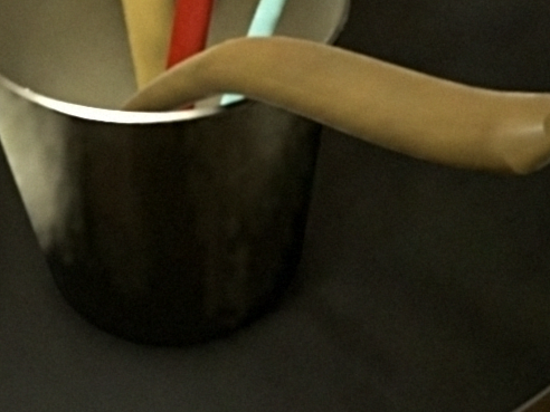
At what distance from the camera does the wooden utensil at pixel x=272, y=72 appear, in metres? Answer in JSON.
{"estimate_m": 0.179}
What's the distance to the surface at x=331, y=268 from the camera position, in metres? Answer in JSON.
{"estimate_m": 0.366}
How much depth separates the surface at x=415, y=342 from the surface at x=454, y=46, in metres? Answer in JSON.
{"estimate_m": 0.123}
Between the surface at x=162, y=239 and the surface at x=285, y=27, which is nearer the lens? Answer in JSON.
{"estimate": "surface at x=162, y=239"}
